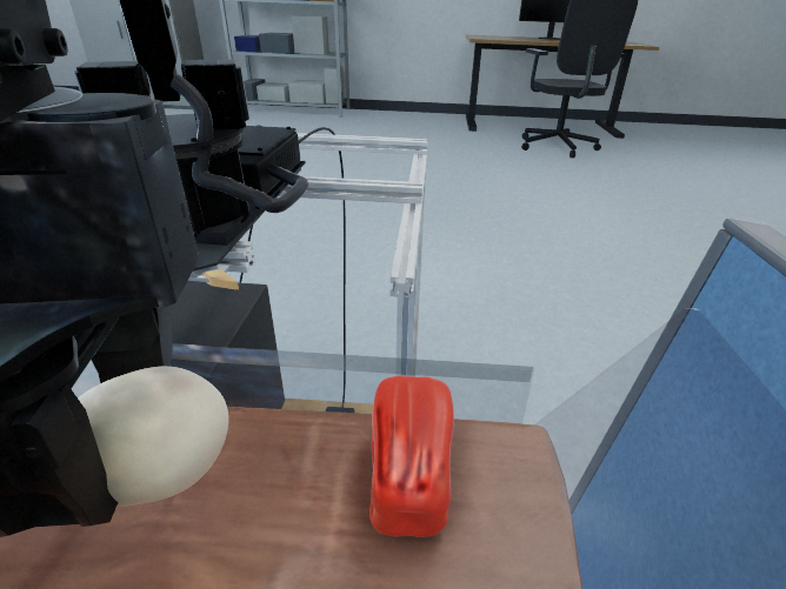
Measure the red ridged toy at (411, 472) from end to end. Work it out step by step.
Actual size: about 6.9 cm
Opposite edges: (410, 535), (414, 376)
Size in the image = sqrt((414 - 410)^2 + (535 - 376)^2) = 159 px
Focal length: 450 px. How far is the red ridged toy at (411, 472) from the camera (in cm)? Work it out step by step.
Depth = focal length * actual size / size in the image = 450 * 6.9 / 159 = 19.5 cm
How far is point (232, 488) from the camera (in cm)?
21.3
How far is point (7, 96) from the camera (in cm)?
8.6
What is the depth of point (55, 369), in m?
0.102
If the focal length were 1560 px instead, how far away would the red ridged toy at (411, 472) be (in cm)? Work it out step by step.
Depth = focal length * actual size / size in the image = 1560 * 6.9 / 159 = 67.7 cm
